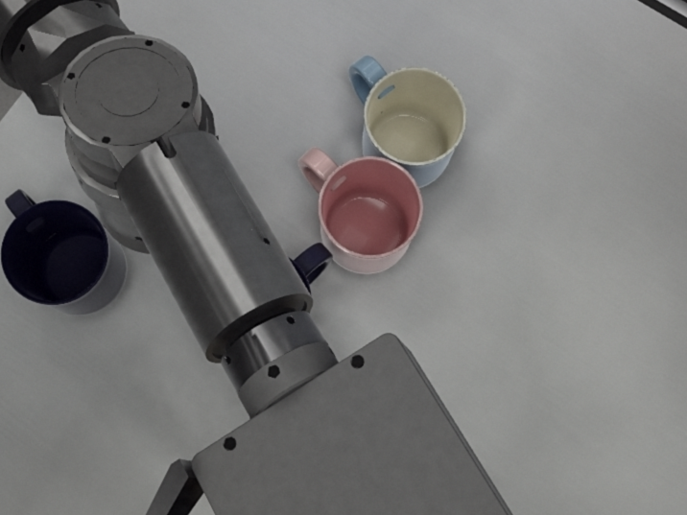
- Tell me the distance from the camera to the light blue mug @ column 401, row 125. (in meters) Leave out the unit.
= 0.870
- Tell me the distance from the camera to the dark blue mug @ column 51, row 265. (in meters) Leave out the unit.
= 0.841
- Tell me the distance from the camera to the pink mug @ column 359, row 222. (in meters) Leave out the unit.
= 0.854
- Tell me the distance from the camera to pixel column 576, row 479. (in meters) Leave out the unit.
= 0.825
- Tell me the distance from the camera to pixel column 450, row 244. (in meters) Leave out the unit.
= 0.858
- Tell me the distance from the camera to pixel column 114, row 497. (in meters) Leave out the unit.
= 0.815
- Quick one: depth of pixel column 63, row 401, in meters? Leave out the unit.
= 0.828
